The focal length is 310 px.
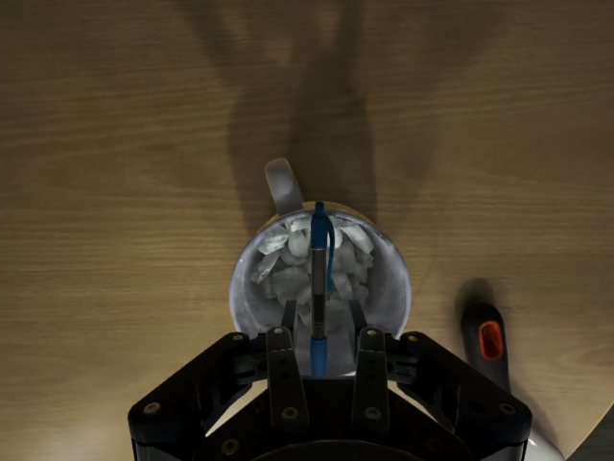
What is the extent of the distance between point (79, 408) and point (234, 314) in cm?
25.7

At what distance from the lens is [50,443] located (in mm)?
338

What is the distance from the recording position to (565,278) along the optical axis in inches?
11.51

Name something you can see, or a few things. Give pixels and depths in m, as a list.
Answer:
- blue pen (319, 255): 0.188 m

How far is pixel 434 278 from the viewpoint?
0.966 feet

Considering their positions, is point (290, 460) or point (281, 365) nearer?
point (290, 460)

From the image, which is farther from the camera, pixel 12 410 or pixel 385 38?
pixel 12 410

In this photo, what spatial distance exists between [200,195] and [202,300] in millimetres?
100

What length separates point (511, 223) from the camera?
282 mm

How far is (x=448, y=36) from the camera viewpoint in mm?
252

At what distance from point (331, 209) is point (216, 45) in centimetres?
17.5

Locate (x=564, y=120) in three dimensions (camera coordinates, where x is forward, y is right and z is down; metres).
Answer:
(0.264, 0.220, -0.094)

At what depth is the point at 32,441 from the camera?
0.338m

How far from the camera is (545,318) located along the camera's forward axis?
0.301 metres

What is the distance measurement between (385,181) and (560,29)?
0.599ft

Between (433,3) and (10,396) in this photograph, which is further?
(10,396)

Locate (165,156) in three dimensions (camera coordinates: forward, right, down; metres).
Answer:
(0.275, -0.122, -0.064)

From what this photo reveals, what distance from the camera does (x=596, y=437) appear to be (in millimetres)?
1178
